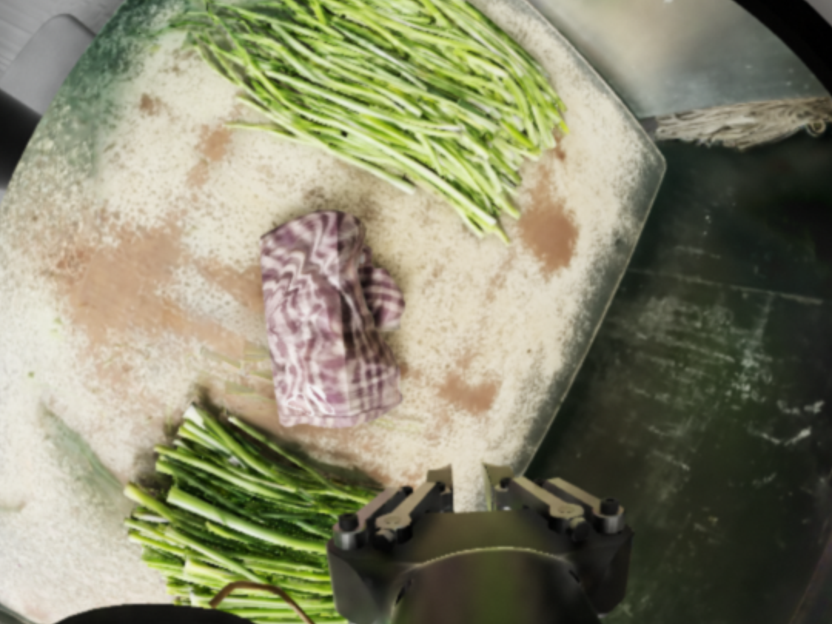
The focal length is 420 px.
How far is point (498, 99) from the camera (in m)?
0.363
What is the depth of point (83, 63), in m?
0.200
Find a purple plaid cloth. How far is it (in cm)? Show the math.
Location: (350, 364)
Edge pixels: (266, 325), (405, 310)
Size in the image = sqrt((405 - 266)**2 + (325 - 310)**2) = 140 px
Physical size ~ 12.0 cm
Depth = focal length * physical size / size in the image = 420 * 12.0 / 140 = 36.0 cm
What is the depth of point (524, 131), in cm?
41.3
